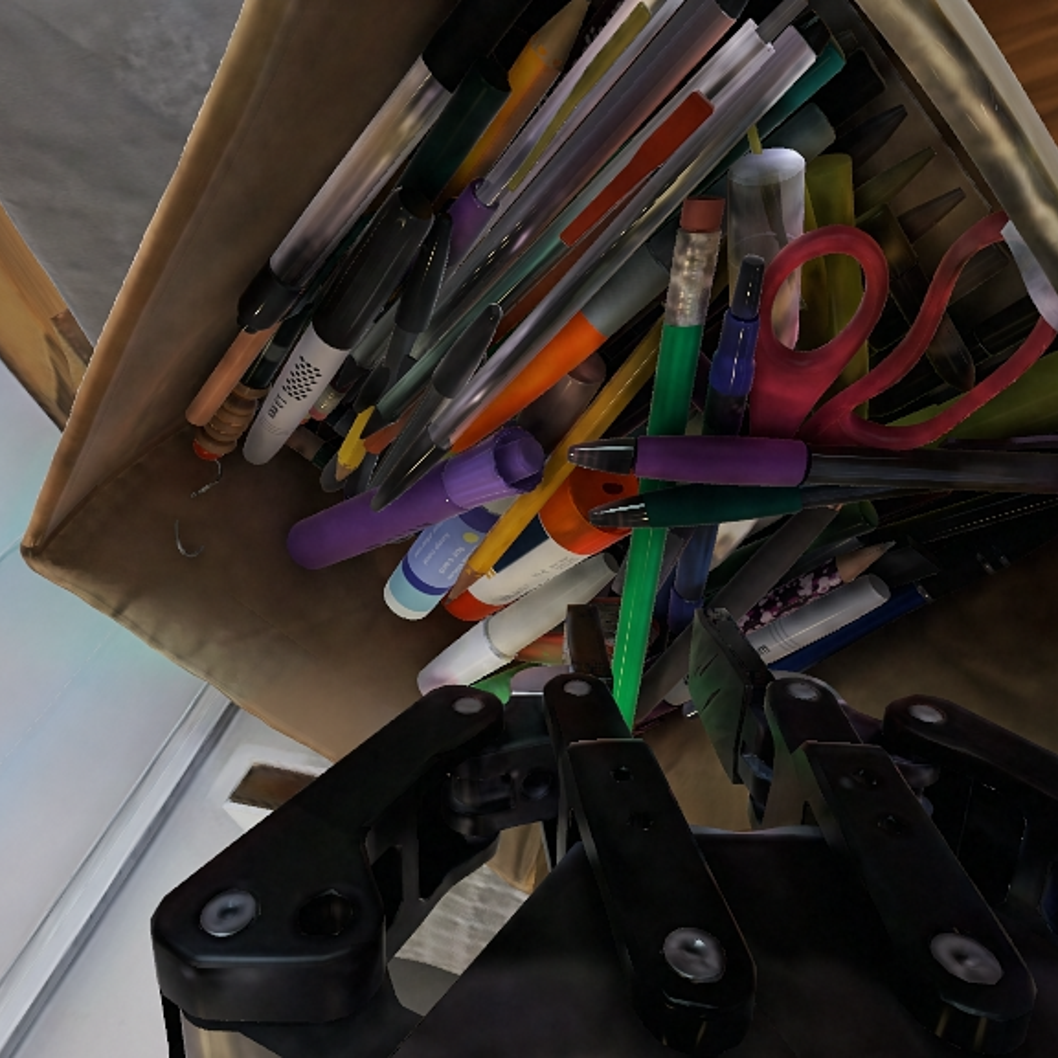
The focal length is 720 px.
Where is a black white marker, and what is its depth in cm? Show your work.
Position in the image: (371, 294)
Edge pixels: (313, 314), (359, 341)
Apparent span = sqrt((359 - 313)^2 + (341 - 314)^2) = 53 px
Real span ≈ 1.3 cm
Distance = focal length * real span / apparent span = 720 * 1.3 / 53 = 17.7 cm
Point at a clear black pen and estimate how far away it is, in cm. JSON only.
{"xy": [359, 175], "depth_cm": 15.7}
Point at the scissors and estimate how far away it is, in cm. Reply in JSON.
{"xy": [779, 405], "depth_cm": 16.4}
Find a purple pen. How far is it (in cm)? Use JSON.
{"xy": [726, 456], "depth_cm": 16.0}
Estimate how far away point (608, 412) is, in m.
0.182
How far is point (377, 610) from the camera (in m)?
0.276
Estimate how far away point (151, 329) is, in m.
0.150
